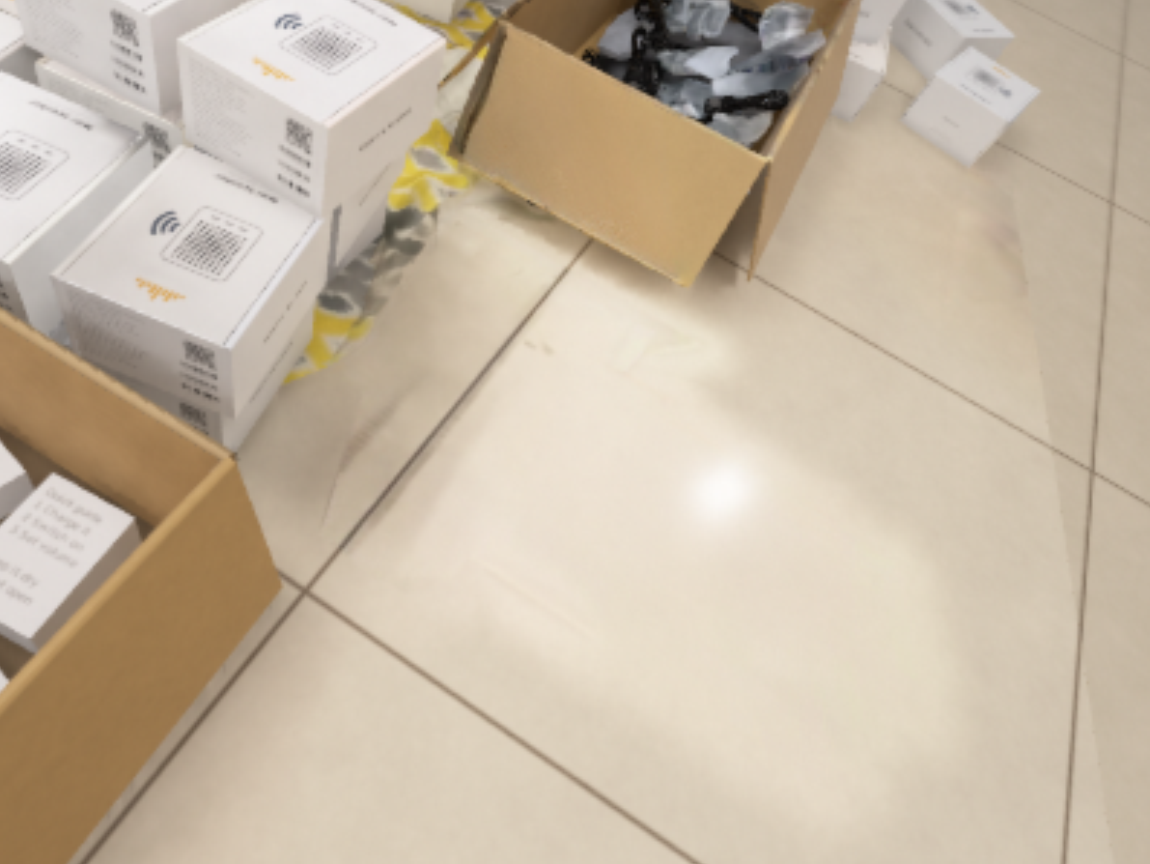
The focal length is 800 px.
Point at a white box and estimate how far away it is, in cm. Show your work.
Position in the image: (986, 94)
Edges: (932, 78), (1004, 132)
Apparent size = √((1004 − 932)² + (132 − 78)²) = 90 px
Real size ≈ 13.5 cm
Distance from the camera = focal length × real size ÷ apparent size = 800 × 13.5 ÷ 90 = 120.0 cm
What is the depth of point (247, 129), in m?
0.582
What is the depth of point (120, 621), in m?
0.425
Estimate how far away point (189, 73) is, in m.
0.574
